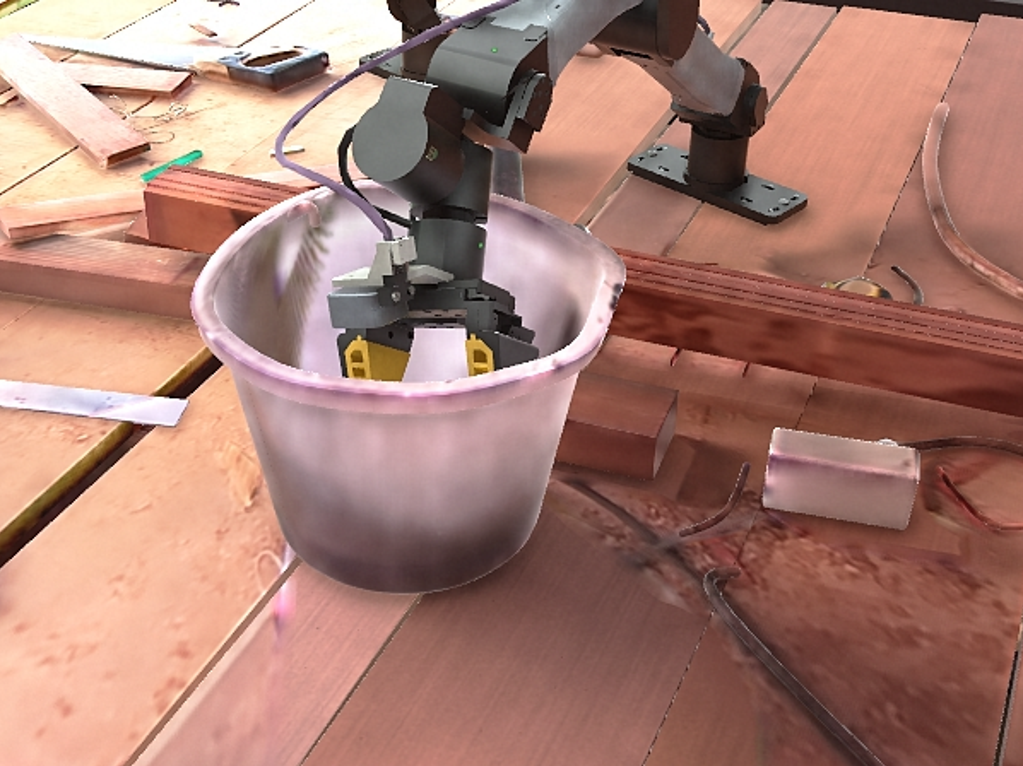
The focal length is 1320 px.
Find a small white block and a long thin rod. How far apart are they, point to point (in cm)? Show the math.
Small white block: at (876, 486), depth ~ 96.7 cm
Long thin rod: at (710, 585), depth ~ 92.9 cm
Gap in the image plane ~ 14.6 cm
Depth gap = 96.7 - 92.9 = 3.8 cm
Distance = sqrt(gap in the image plane**2 + depth gap**2) = sqrt(14.6**2 + 3.8**2) = 15.1 cm
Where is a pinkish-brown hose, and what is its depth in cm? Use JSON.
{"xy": [970, 259], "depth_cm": 129.3}
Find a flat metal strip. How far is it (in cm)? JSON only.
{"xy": [158, 411], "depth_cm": 112.2}
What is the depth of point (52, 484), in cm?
104.8
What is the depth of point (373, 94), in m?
1.692
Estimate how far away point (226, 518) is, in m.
1.010
